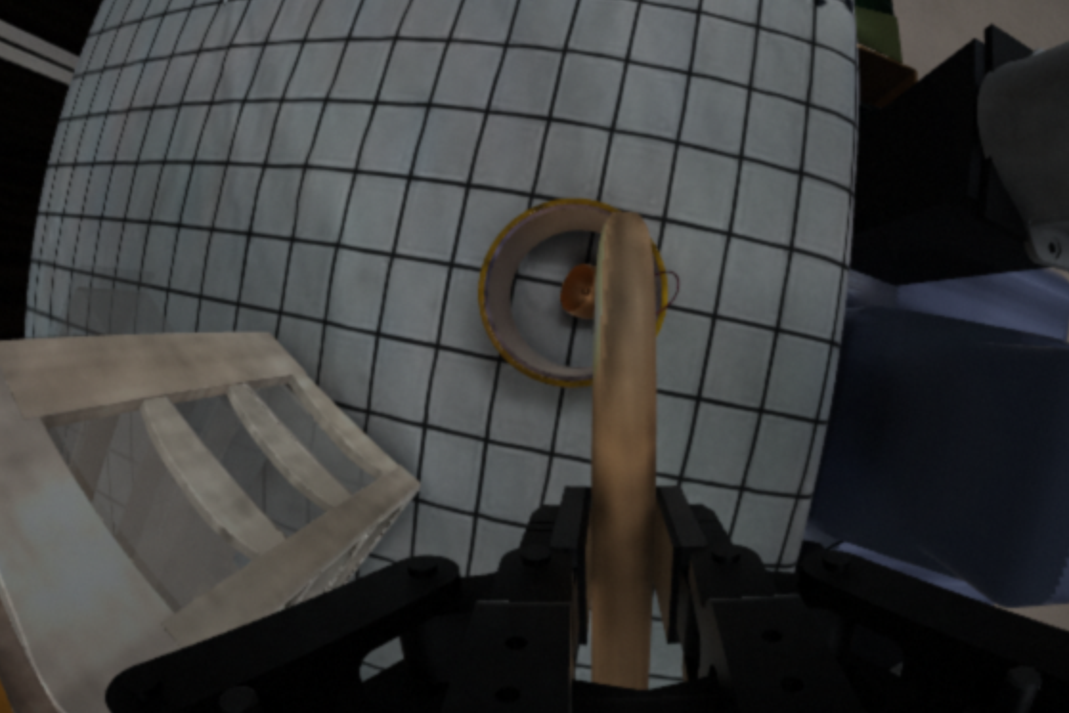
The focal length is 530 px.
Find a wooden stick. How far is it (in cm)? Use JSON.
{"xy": [612, 576], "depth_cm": 11.3}
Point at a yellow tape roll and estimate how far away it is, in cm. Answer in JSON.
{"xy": [496, 306], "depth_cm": 25.3}
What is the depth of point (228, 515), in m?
0.160
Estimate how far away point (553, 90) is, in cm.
28.4
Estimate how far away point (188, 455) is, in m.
0.163
